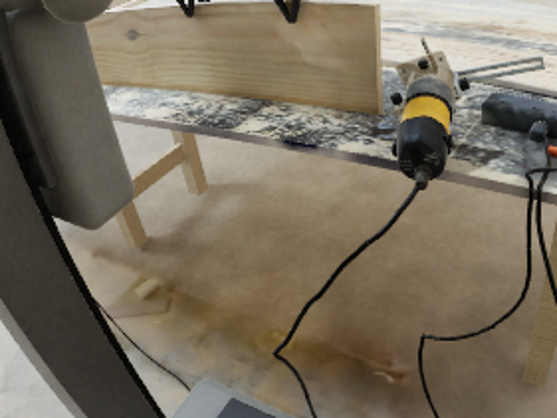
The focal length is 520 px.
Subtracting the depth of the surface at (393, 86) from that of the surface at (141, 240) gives 1.30 metres.
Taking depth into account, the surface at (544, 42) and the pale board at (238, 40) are 0.71 metres apart.
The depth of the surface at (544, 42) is 1.08 metres.
